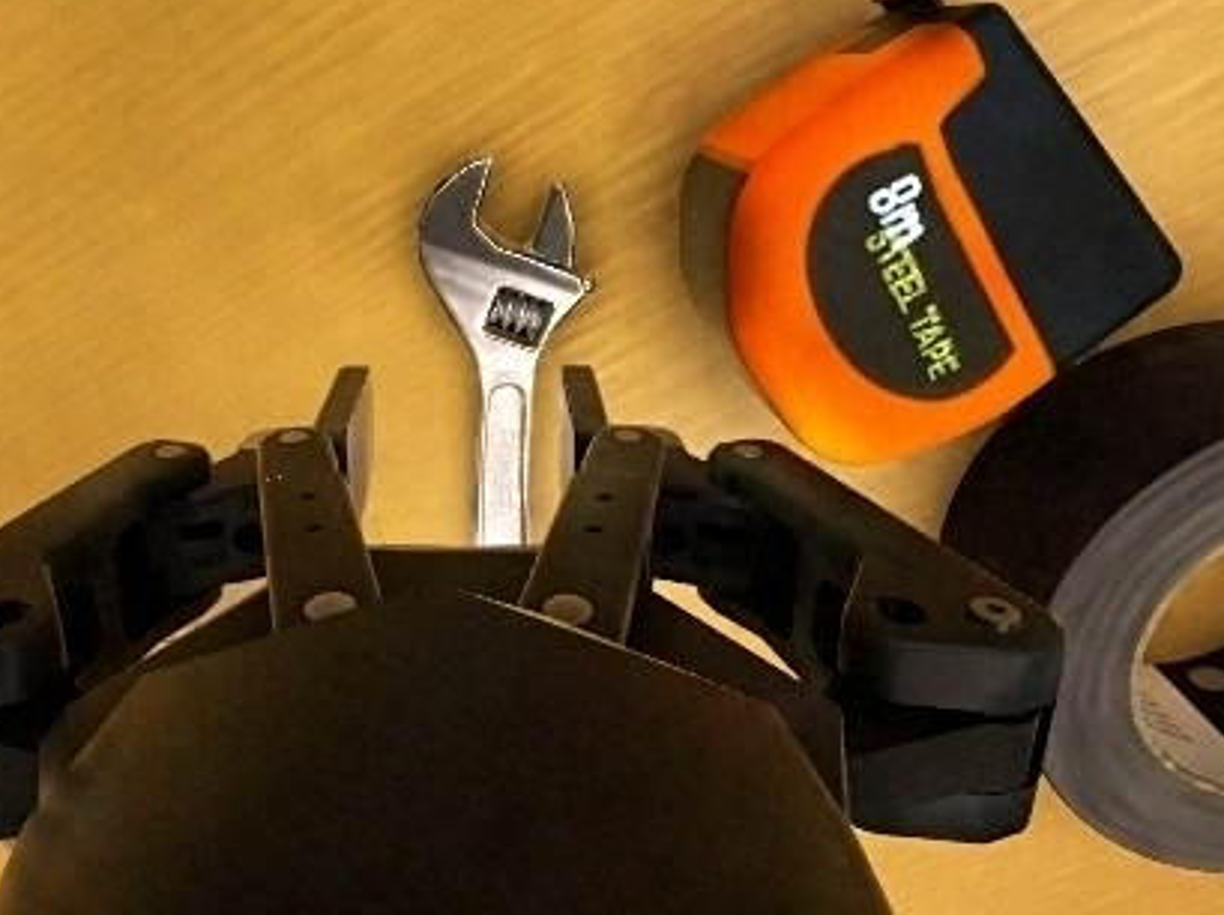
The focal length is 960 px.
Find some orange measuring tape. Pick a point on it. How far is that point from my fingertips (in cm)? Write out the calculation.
Where the fingertips would meet: at (465, 411), depth ≈ 20.5 cm
Orange measuring tape: at (890, 297), depth ≈ 18.7 cm
Forward = object depth - fingertip depth = 18.7 - 20.5 = -1.8 cm
Right of the fingertips ≈ 8.3 cm
Down from the fingertips ≈ -2.4 cm
Total distance = √(forward² + right² + down²) = √((-1.8)² + 8.3² + (-2.4)²) = 8.8 cm
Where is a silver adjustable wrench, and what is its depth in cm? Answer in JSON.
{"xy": [468, 273], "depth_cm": 22.8}
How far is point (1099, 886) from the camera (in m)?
0.300
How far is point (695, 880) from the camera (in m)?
0.051
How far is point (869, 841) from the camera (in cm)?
29.6
